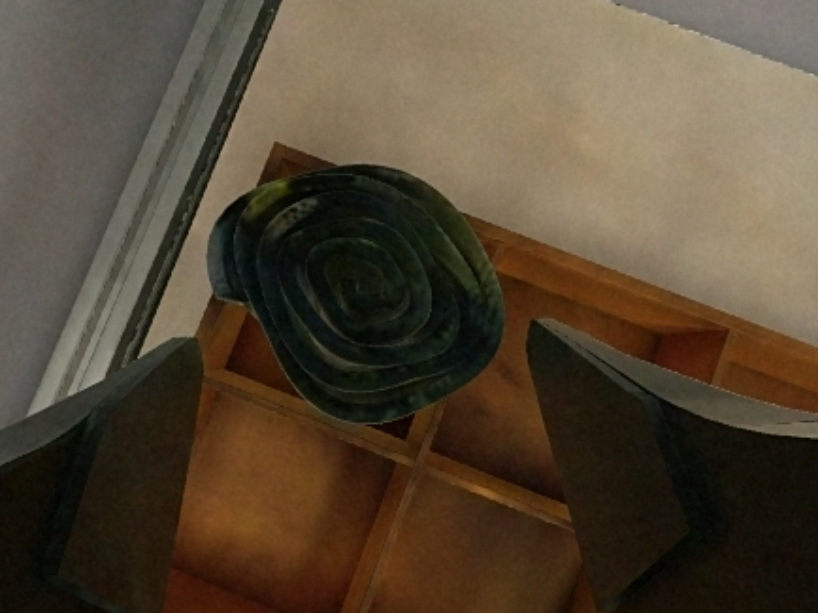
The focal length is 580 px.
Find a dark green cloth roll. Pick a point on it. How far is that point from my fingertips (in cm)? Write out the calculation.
Where the fingertips would meet: at (360, 317), depth ≈ 14.4 cm
Dark green cloth roll: at (296, 244), depth ≈ 17.6 cm
Ahead = object depth - fingertip depth = 17.6 - 14.4 = 3.2 cm
Right of the fingertips ≈ -1.9 cm
Down from the fingertips ≈ -2.2 cm
Straight-line distance = √(ahead² + right² + down²) = √(3.2² + (-1.9)² + (-2.2)²) = 4.3 cm
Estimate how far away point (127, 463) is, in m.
0.103
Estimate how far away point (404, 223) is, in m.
0.177
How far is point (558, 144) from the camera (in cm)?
25.4
